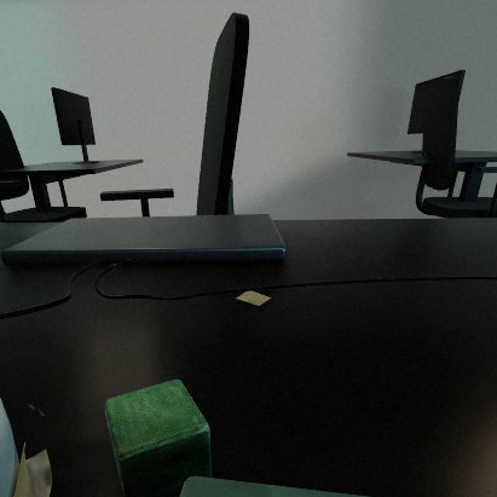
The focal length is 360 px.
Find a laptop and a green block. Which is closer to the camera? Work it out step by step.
Laptop: pixel (167, 243), depth ~ 36.9 cm
Green block: pixel (178, 435), depth ~ 10.9 cm
Comparison: 10.9 < 36.9
Closer: green block
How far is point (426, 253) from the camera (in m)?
0.366
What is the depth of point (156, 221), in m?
0.474
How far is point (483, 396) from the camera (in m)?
0.165
